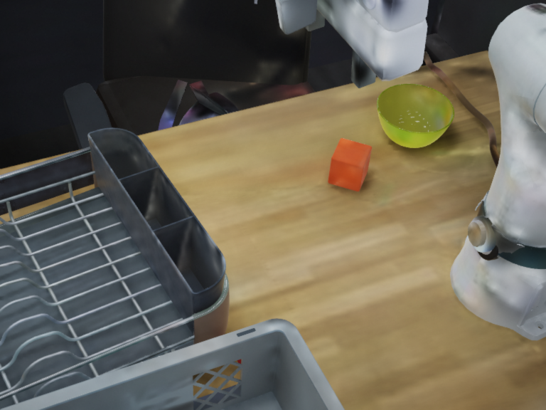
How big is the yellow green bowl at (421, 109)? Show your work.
Physical span: about 12.1 cm
Edges: (378, 116), (454, 116)
Span in pixels = 454 - 378 = 76 px
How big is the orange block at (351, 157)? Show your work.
Physical span: about 7.0 cm
Edges: (343, 187), (356, 141)
Span in pixels = sqrt((356 - 343)^2 + (187 - 141)^2) = 48 px
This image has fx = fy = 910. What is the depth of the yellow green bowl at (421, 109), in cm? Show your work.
Distance from the camera = focal length * physical span / span in pixels = 910 * 12.1 / 76 = 144.9 cm
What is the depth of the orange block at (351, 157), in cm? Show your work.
Distance from the camera = focal length * physical span / span in pixels = 910 * 7.0 / 48 = 132.7 cm
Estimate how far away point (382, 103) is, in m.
1.44
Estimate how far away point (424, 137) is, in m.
1.38
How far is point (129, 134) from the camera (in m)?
1.18
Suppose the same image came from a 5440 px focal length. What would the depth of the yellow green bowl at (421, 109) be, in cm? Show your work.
Distance from the camera = focal length * physical span / span in pixels = 5440 * 12.1 / 76 = 866.1 cm
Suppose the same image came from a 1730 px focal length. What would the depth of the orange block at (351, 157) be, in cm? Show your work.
Distance from the camera = focal length * physical span / span in pixels = 1730 * 7.0 / 48 = 252.3 cm
